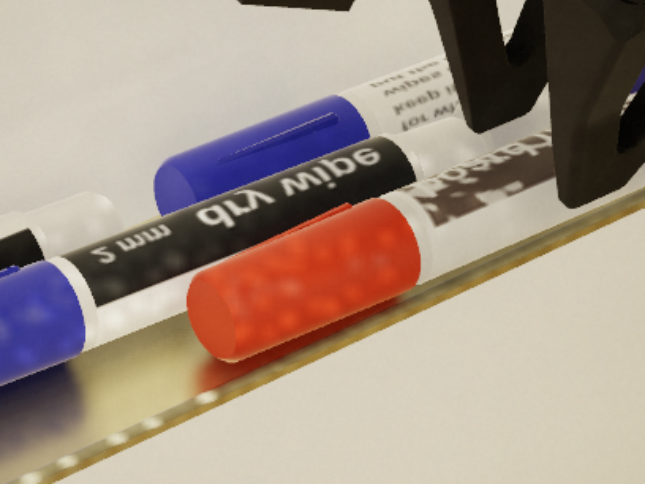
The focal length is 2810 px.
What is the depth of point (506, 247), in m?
0.535
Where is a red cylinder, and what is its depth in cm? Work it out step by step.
Pixel: (312, 260)
Edges: (191, 326), (412, 231)
Size in pixels = sqrt((412 - 191)**2 + (326 - 231)**2) = 241 px
Actual size ~ 4.4 cm
Distance = focal length * actual size / size in pixels = 2810 * 4.4 / 241 = 51.3 cm
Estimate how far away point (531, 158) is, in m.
0.529
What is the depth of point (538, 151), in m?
0.531
